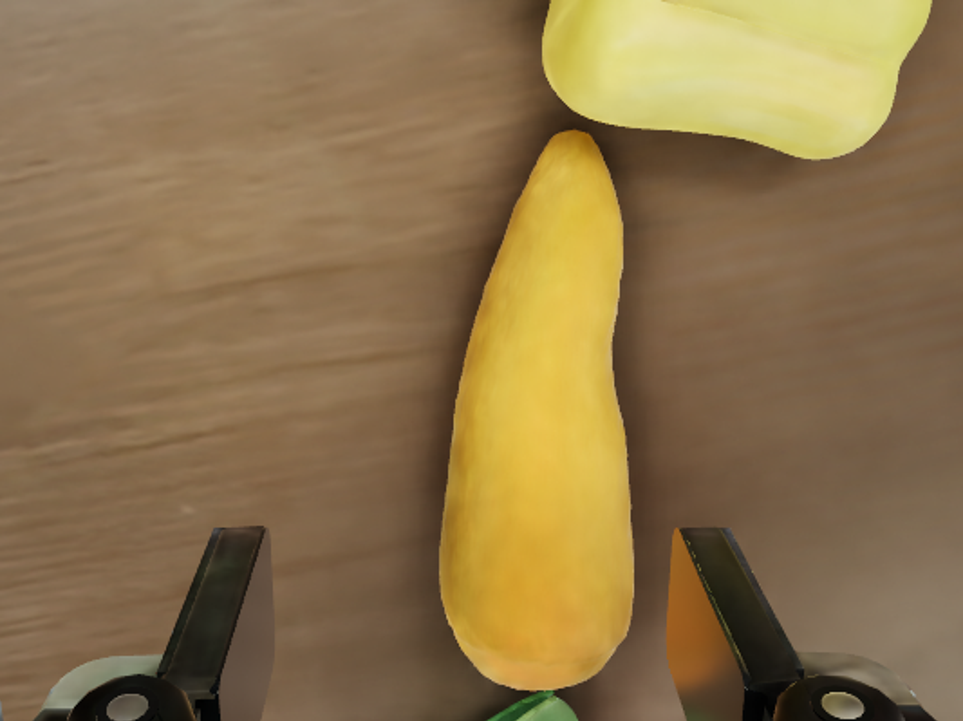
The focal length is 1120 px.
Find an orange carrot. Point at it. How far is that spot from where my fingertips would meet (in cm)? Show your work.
Where the fingertips would meet: at (469, 571), depth ≈ 16.0 cm
Orange carrot: at (568, 492), depth ≈ 21.1 cm
Ahead = object depth − fingertip depth = 21.1 − 16.0 = 5.1 cm
Right of the fingertips ≈ 2.0 cm
Down from the fingertips ≈ -0.5 cm
Distance = √(ahead² + right² + down²) = √(5.1² + 2.0² + (-0.5)²) = 5.5 cm
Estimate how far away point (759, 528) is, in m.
0.245
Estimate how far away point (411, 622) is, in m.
0.254
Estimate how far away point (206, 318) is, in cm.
23.2
